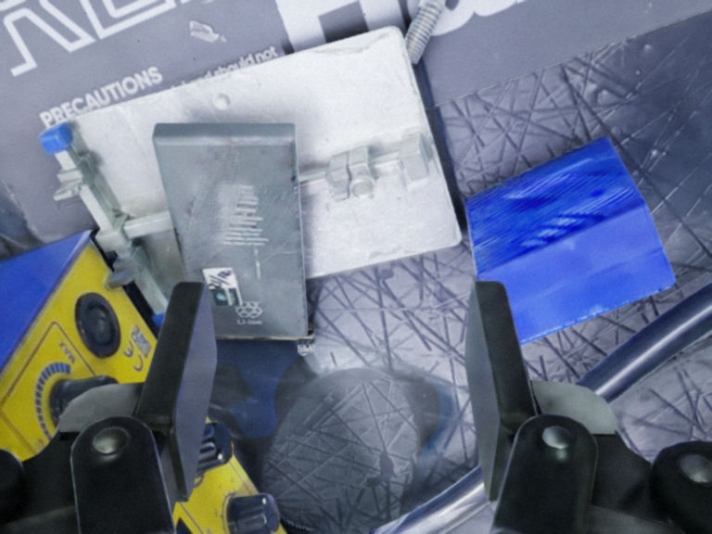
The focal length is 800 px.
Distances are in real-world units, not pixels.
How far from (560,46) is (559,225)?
0.195ft

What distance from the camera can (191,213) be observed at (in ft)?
0.82

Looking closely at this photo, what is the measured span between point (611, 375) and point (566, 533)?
0.18 metres

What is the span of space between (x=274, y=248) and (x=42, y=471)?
0.15 m

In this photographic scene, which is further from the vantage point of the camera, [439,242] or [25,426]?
[439,242]

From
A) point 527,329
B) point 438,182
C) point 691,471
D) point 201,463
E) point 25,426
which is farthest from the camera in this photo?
point 201,463

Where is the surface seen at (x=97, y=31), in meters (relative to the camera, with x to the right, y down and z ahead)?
(-0.081, -0.074, 0.250)

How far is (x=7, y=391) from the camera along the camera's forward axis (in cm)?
21.2

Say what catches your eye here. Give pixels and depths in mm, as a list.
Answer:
- dark grey phone battery (214, 214): 250 mm
- black heat gun hose (629, 362): 270 mm
- blue block (566, 223): 225 mm
- small ridged metal cylinder (425, 9): 233 mm

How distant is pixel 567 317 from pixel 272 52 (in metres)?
0.12

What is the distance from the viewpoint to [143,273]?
0.28 m

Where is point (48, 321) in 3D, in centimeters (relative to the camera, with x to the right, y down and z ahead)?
(-9.2, 1.6, 23.8)

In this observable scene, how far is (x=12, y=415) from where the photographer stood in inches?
8.28

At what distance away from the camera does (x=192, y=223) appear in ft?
0.83

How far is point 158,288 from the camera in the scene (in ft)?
0.93

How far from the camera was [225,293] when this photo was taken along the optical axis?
0.910 ft

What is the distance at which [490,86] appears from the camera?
25.3cm

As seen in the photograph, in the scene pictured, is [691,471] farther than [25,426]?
No
